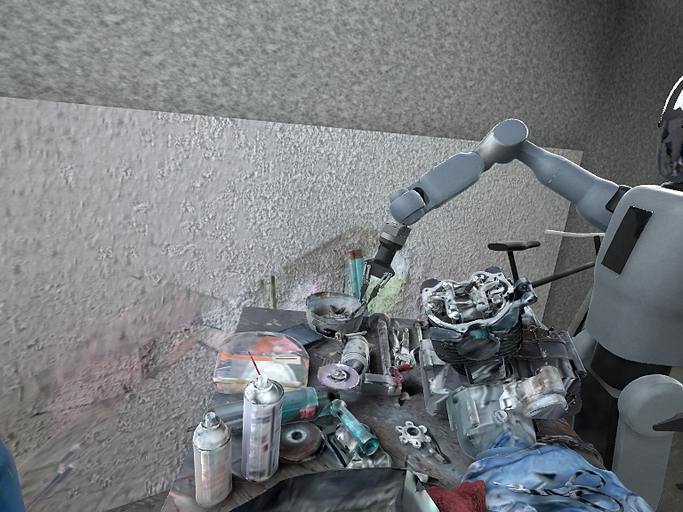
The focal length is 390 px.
Operator: The white spray can located at x=210, y=469 — depth?
(A) 58.2 cm (B) 6.1 cm (C) 27.4 cm (D) 12.9 cm
Robot: A
Operator: Could you work out the distance between the starter motor located at x=354, y=353 and the white spray can located at x=210, y=469?
(A) 81.4 cm (B) 45.0 cm
Robot: B
Operator: From the camera, how far is the surface at x=214, y=499?
(A) 27.7 cm (B) 60.4 cm
Robot: B
Operator: what is distance of the motorcycle engine located at x=466, y=378 to the camera
(A) 164.4 cm (B) 75.7 cm (C) 357.1 cm (D) 775.6 cm
Robot: B
Operator: Which one is less deep in the scene, the starter motor located at x=354, y=353 or the blue rag located at x=530, y=468?
(A) the starter motor (B) the blue rag
Robot: B
Operator: Can you see whether the surface at x=389, y=359 or the surface at x=648, y=266 is farther from the camera?
(A) the surface at x=389, y=359 (B) the surface at x=648, y=266
Robot: A
